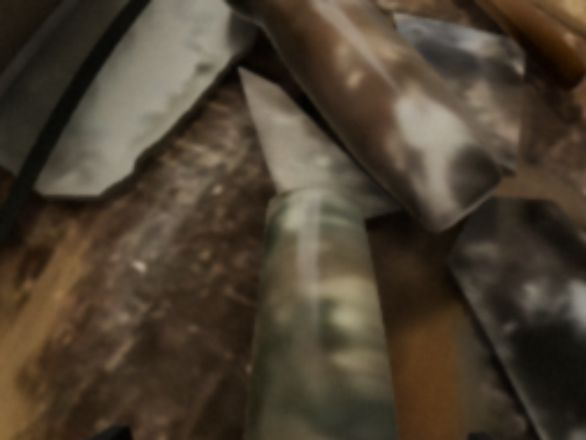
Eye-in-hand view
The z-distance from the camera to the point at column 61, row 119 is 5 inches.
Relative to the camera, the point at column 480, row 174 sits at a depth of 4 inches.
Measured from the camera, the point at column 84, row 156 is 5 inches away.
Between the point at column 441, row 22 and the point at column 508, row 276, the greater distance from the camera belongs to the point at column 441, row 22.
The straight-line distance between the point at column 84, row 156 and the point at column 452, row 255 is 4 inches.
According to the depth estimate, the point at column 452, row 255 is 5 inches from the camera.
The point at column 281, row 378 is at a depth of 4 inches.
